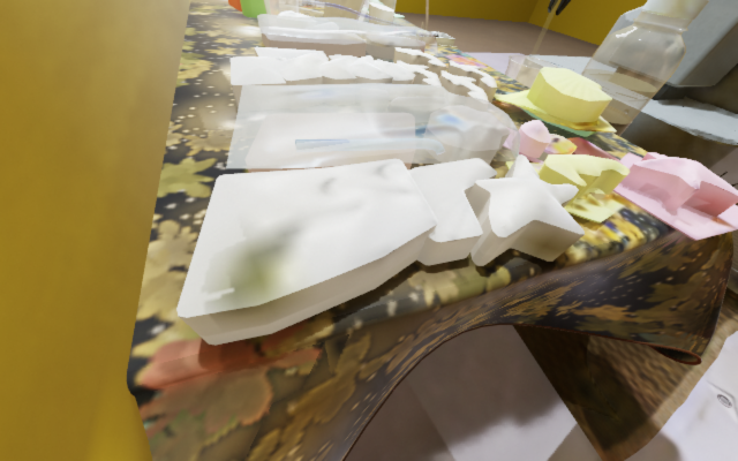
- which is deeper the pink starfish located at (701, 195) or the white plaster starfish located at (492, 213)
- The pink starfish
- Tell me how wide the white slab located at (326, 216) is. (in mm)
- Roughly 64 mm
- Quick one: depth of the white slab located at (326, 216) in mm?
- Roughly 96 mm
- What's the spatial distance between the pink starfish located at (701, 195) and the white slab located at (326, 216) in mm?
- Roughly 251 mm
